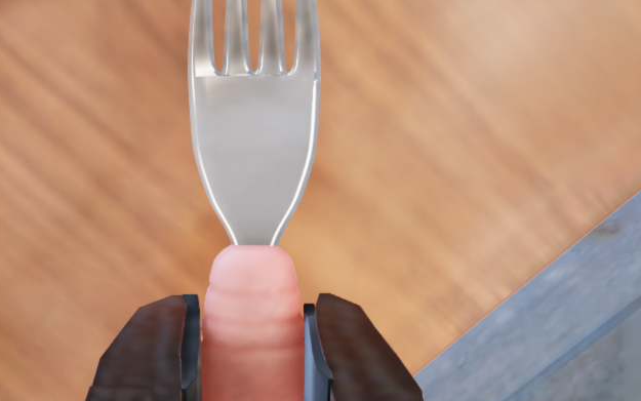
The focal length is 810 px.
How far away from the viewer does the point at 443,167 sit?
22.9 centimetres

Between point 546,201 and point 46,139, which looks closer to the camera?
point 46,139

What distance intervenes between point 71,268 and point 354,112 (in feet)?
0.300

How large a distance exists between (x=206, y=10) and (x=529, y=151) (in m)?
0.116

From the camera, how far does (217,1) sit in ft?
0.682

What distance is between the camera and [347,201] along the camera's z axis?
0.229m

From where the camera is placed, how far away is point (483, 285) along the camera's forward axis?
9.53 inches

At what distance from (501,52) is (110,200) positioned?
11.3 cm

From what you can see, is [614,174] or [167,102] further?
[614,174]

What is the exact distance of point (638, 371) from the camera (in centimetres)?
30.7

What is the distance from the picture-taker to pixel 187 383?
0.427ft

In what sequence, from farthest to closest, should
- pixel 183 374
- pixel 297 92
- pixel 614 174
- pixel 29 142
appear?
pixel 614 174, pixel 29 142, pixel 297 92, pixel 183 374

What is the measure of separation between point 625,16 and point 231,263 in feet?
0.431

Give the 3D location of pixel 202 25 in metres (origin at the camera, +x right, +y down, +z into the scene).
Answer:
(-0.022, -0.032, 0.148)

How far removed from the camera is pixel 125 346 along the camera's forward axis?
0.138 m

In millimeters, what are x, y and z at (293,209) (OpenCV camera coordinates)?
(-5, 2, 158)

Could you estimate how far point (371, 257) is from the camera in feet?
0.772
